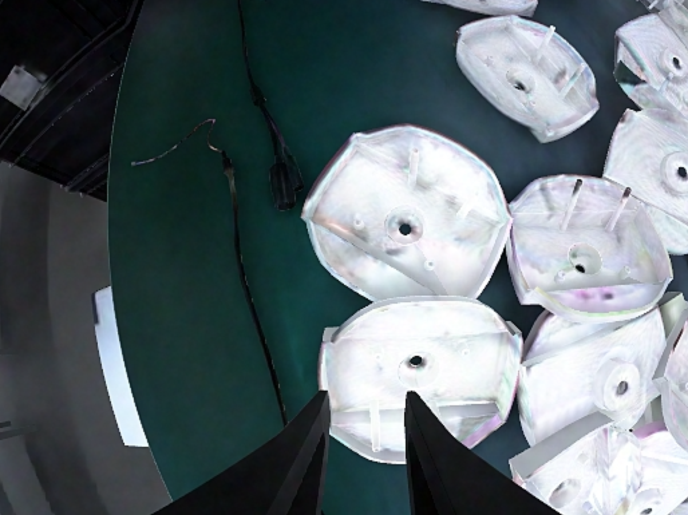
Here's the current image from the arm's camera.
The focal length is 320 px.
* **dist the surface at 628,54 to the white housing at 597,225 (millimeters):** 189
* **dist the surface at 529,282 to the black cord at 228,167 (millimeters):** 214
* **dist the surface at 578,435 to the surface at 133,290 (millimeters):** 325
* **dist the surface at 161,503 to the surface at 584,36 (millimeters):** 1840
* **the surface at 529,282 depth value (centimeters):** 16.0
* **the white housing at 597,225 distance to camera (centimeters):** 16.8
